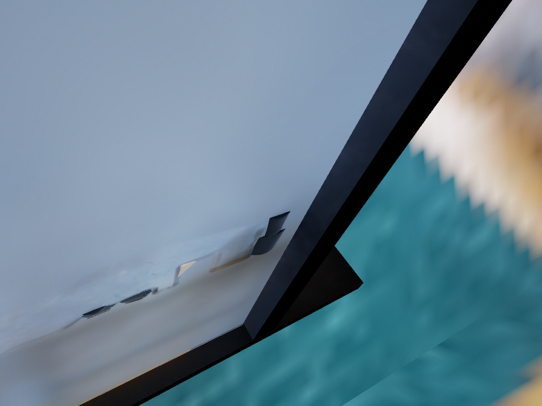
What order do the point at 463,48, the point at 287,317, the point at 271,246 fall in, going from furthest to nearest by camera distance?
the point at 287,317
the point at 271,246
the point at 463,48

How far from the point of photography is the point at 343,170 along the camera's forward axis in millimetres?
1235

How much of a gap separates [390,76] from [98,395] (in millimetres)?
1756

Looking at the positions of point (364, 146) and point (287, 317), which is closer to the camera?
point (364, 146)

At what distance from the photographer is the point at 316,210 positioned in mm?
1391

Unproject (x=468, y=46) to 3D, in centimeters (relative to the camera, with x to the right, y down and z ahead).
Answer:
(46.2, -36.8, 93.7)

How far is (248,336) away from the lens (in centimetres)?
211.9

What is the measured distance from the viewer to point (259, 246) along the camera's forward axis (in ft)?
4.67

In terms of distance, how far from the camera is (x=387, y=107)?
1.05 meters

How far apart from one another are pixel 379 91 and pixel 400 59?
9.8 centimetres

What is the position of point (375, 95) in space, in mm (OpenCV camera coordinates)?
(283, -290, 1067)

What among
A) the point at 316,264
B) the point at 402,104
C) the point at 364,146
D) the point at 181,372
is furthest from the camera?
the point at 181,372

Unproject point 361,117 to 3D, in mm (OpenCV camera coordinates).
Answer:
(257, -245, 1125)

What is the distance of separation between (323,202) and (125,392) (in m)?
1.28

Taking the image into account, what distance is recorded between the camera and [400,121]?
1.04 metres

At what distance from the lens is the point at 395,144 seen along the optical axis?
1140 millimetres

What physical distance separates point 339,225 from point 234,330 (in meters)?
1.02

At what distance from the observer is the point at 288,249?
5.246ft

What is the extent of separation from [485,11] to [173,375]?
186.0 cm

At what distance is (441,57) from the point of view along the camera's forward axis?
0.91 metres

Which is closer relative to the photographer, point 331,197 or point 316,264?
point 331,197

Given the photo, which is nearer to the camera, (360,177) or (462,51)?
(462,51)

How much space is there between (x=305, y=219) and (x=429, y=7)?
2.586ft
